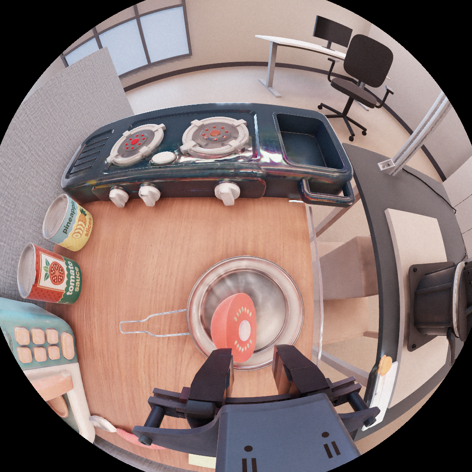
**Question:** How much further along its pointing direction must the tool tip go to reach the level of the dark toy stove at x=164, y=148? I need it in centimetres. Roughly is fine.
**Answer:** about 9 centimetres

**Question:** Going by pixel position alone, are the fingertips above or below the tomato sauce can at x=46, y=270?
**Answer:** below

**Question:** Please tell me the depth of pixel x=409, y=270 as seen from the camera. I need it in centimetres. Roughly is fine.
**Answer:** about 15 centimetres

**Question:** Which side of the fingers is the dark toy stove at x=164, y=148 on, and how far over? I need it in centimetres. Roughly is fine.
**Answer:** left by 10 centimetres

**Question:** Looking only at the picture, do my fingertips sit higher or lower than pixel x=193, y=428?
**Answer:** higher

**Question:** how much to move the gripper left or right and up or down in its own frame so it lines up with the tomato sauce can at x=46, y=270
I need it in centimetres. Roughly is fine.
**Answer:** left by 22 centimetres, up by 4 centimetres

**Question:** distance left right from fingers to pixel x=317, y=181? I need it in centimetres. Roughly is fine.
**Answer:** right by 8 centimetres

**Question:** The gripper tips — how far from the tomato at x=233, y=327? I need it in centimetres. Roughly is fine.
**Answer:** about 3 centimetres

